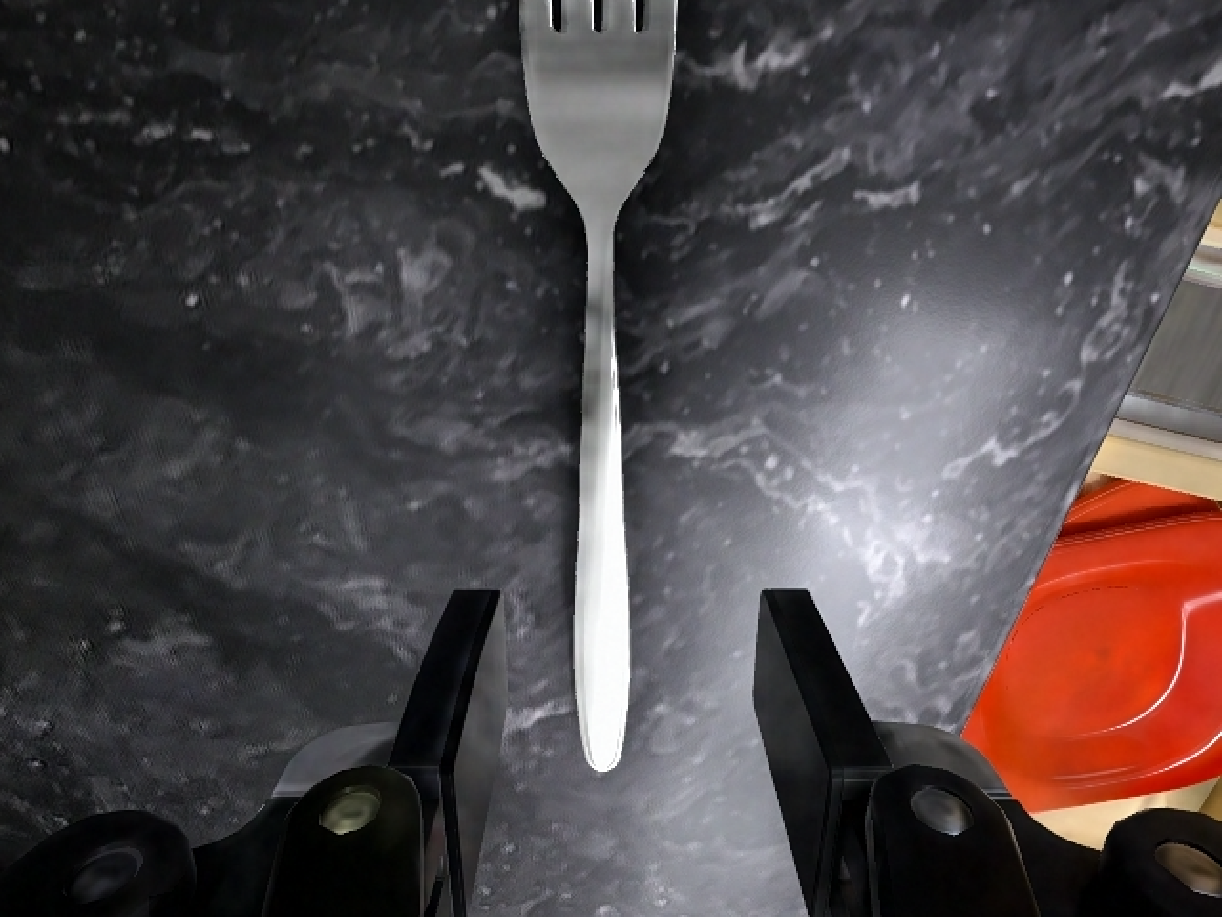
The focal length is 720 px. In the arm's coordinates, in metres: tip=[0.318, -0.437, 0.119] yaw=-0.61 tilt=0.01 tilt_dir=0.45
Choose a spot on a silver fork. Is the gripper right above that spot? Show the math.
Silver fork: pixel (589, 98)
Going straight down, the gripper lands at: (624, 533)
Error right in the picture ≈ -0.006 m
Error up in the picture ≈ 0.082 m
Picture right, in the arm's axes = (cos(yaw), sin(yaw)) = (cos(-0.61), sin(-0.61)) = (0.820, -0.573)
Picture up, in the arm's axes = (-sin(yaw), cos(yaw)) = (0.573, 0.820)
Move = error right · picture right + error up · picture up = -0.006 · (0.820, -0.573) + 0.082 · (0.573, 0.820) = (0.042, 0.071) m
Goal = tip + move = (0.318, -0.437) + (0.042, 0.071) = (0.360, -0.366) m
Length of the move = √(0.042² + 0.071²) = 0.082 m
Lined up (within 0.02 m)? 0.082 ≥ 0.02, so no
